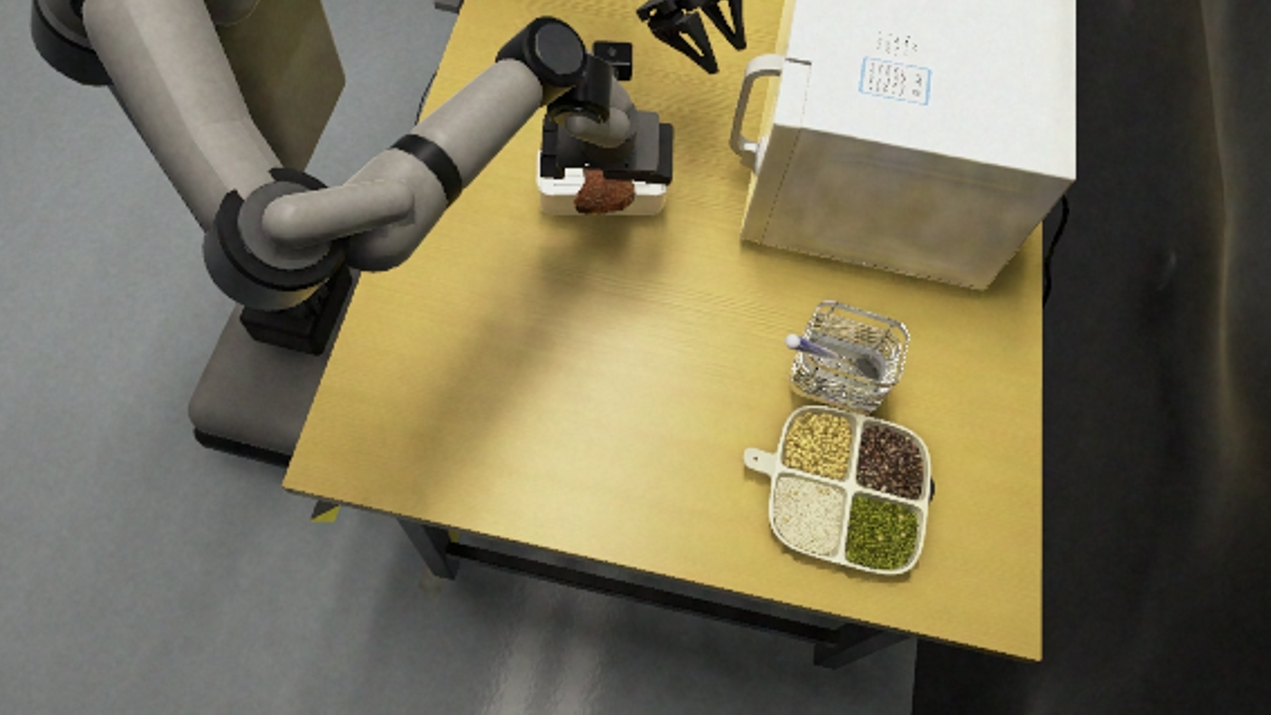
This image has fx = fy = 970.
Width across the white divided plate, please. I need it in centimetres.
about 19.5 cm
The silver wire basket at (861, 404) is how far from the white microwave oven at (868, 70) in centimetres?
about 35.5 cm
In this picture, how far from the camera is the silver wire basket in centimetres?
about 105.3 cm
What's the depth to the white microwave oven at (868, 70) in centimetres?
about 98.3 cm
